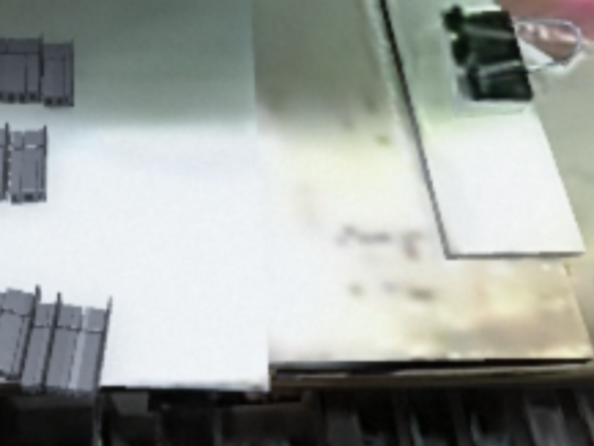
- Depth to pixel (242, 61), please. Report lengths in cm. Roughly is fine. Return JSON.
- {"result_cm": 24}
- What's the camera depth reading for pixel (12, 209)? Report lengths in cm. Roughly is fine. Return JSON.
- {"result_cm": 18}
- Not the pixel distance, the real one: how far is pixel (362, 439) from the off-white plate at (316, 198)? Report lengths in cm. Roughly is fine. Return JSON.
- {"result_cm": 24}
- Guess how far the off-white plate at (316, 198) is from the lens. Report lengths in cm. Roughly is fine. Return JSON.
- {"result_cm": 21}
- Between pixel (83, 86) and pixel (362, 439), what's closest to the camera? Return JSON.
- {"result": "pixel (83, 86)"}
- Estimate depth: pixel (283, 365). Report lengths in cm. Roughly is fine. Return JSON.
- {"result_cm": 18}
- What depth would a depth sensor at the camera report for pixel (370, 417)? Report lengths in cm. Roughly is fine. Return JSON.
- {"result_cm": 41}
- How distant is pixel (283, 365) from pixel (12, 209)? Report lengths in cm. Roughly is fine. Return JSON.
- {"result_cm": 9}
